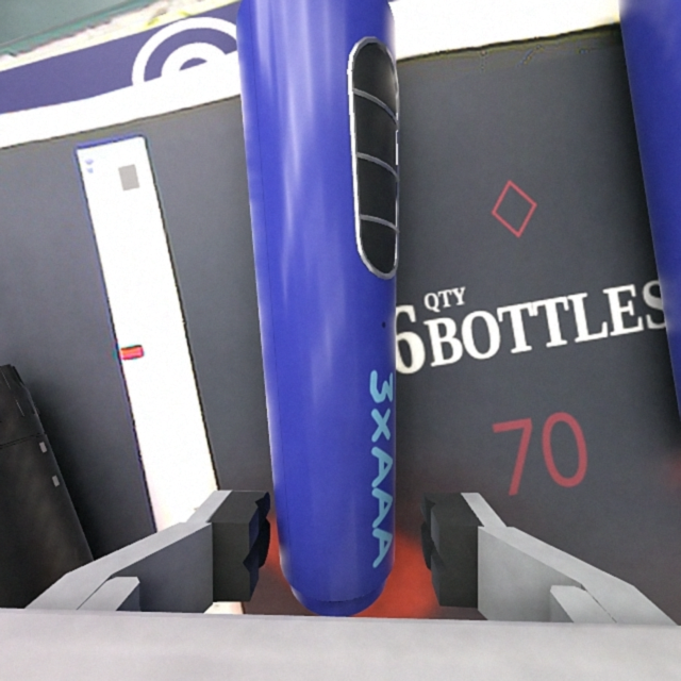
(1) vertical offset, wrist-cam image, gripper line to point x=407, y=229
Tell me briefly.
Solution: 3.4 inches up.
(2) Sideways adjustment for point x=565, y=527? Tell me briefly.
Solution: For point x=565, y=527: 2.9 inches right.
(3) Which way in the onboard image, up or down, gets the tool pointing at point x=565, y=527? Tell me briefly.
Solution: Looks like down.
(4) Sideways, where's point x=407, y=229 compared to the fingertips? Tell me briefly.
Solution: Approximately 0.8 inches right.
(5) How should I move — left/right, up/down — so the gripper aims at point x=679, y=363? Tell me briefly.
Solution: 3.8 inches right and 1.7 inches up.
